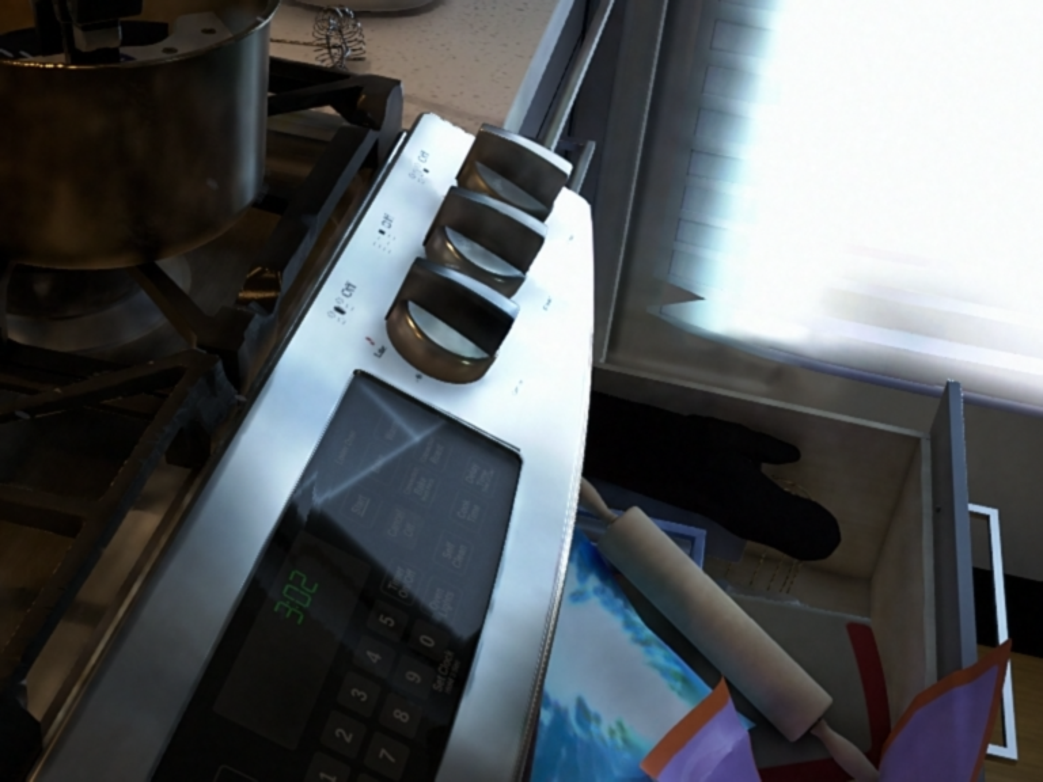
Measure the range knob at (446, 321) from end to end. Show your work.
Physical size ≈ 5.6 cm
Opposite edges: (396, 293), (505, 354)
Apparent size = sqrt((505 - 396)^2 + (354 - 293)^2) = 125 px
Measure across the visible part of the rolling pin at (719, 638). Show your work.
Physical size ≈ 5.7 cm
Opposite edges: (703, 655), (745, 613)
Apparent size = sqrt((745 - 703)^2 + (655 - 613)^2) = 59 px
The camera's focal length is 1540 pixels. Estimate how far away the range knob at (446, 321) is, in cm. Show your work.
Distance = focal length * physical size / apparent size = 1540 * 5.6 / 125 = 69.0 cm
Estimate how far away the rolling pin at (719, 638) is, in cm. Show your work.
Distance = focal length * physical size / apparent size = 1540 * 5.7 / 59 = 148.8 cm
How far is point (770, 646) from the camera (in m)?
1.461
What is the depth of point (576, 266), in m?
0.807
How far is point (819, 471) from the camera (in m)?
1.743
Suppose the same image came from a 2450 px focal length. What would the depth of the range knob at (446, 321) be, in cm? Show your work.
Distance = focal length * physical size / apparent size = 2450 * 5.6 / 125 = 109.8 cm
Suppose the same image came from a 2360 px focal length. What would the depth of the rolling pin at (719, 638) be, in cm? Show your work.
Distance = focal length * physical size / apparent size = 2360 * 5.7 / 59 = 228.0 cm
